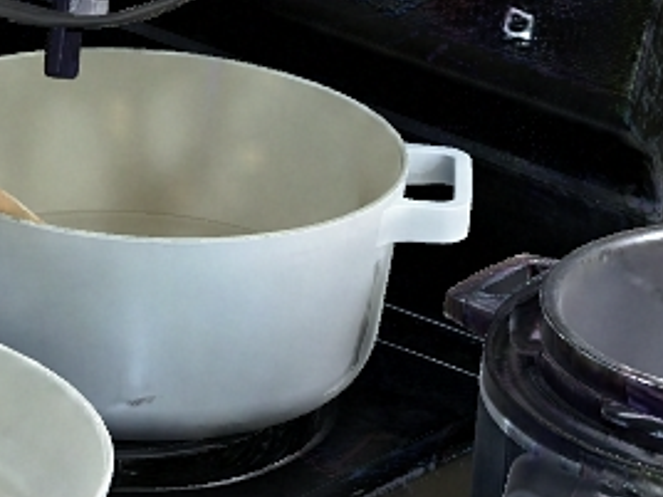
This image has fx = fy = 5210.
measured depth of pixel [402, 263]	257 cm
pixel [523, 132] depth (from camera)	250 cm
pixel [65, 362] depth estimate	234 cm
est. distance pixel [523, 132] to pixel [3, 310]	30 cm
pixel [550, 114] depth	247 cm
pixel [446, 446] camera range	240 cm
